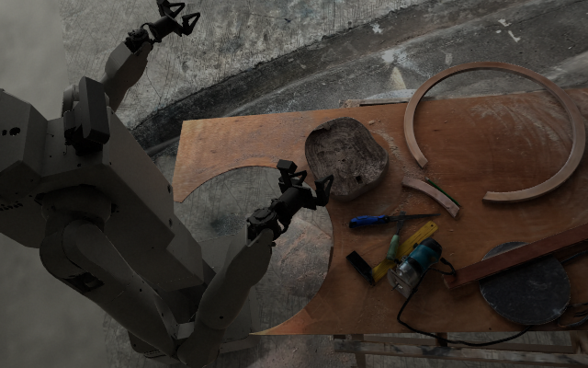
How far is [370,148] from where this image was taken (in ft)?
5.394

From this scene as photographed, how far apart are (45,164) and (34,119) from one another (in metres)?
0.110

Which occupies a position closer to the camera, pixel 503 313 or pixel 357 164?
pixel 503 313

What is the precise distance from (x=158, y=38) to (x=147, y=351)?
1.256 metres

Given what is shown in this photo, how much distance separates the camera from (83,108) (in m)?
1.005

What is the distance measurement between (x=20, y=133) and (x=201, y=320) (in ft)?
2.011

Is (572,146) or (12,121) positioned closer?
(12,121)

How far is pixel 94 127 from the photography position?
0.966 meters

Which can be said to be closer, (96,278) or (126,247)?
(96,278)

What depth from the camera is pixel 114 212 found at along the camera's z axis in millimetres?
1217

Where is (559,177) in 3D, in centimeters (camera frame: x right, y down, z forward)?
(88.0, -2.3, 153.0)

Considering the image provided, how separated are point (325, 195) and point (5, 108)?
772 millimetres

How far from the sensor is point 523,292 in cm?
137.8

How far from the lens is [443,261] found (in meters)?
1.426

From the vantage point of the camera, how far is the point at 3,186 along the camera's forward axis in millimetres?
990

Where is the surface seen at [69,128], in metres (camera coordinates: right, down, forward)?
(-0.491, -0.122, 1.011)

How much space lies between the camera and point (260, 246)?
3.502 ft
